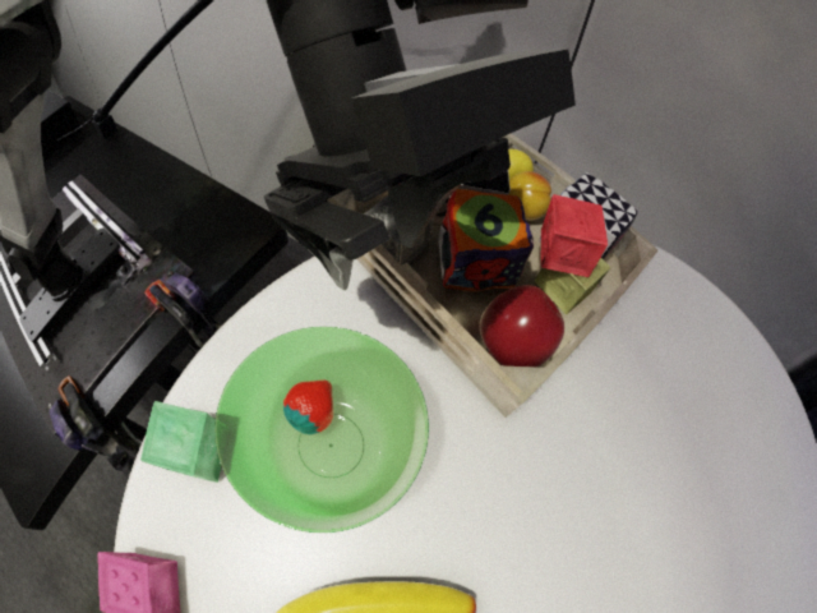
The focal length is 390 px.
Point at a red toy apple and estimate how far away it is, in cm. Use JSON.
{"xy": [531, 318], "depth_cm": 31.5}
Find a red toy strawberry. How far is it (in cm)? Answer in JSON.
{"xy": [308, 415], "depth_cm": 29.6}
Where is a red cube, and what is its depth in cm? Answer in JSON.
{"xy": [563, 247], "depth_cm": 35.0}
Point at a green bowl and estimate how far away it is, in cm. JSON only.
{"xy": [388, 415], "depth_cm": 32.5}
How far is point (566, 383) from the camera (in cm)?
37.4
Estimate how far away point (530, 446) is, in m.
0.34
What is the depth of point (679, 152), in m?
0.58
